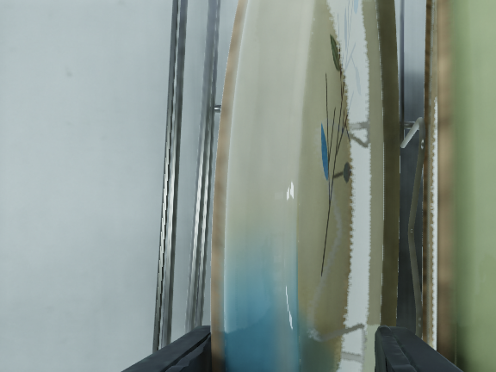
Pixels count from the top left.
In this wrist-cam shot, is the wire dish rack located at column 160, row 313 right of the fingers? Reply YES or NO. NO
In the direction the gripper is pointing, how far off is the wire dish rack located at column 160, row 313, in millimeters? Estimated 38mm.
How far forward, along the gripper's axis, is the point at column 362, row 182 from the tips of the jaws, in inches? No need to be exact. Around 3in to go.
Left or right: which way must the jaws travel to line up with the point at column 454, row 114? The answer is right.
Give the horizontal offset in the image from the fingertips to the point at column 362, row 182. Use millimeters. For the point at column 362, row 182: 15mm to the right.
